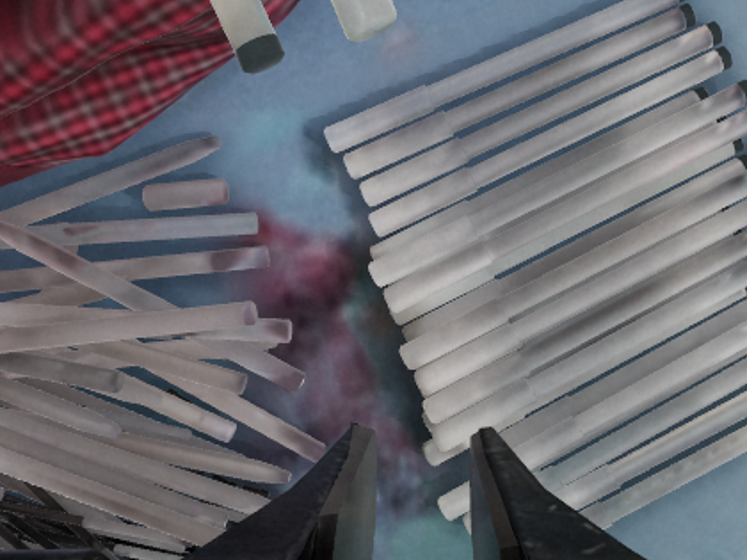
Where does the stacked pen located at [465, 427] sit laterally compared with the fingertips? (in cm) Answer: 1.7 centimeters right
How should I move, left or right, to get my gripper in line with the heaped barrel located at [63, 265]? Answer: Left
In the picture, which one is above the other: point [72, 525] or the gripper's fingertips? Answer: The gripper's fingertips
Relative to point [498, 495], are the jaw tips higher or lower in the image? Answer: Higher
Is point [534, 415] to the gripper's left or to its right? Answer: Right
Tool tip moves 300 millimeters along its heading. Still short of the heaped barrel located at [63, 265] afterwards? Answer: No
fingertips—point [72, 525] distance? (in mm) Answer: 202 millimeters
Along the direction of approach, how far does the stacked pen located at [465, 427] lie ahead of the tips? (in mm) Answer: 75 millimeters
